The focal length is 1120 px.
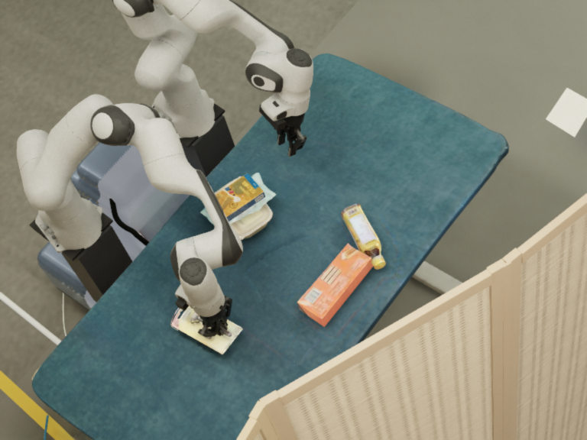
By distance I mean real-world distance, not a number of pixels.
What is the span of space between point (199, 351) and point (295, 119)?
2.281ft

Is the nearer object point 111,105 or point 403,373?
point 403,373

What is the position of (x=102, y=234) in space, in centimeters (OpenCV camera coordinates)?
(-57.6, 4.3, 336.2)

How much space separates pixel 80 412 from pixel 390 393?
3.940 ft

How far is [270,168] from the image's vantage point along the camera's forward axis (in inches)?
133.25

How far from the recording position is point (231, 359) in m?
3.076

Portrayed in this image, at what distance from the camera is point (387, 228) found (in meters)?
3.209

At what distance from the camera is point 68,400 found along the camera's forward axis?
309.2 centimetres

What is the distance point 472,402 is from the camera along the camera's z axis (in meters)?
2.432

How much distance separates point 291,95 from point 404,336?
44.93 inches

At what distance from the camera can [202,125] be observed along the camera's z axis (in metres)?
3.467

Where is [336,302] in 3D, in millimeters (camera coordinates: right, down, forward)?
(118, 227, 3064)

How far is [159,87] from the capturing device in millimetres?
3190

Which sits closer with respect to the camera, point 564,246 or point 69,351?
point 564,246

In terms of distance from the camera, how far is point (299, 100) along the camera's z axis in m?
3.002

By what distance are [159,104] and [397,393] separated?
62.90 inches

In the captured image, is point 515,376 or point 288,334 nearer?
point 515,376
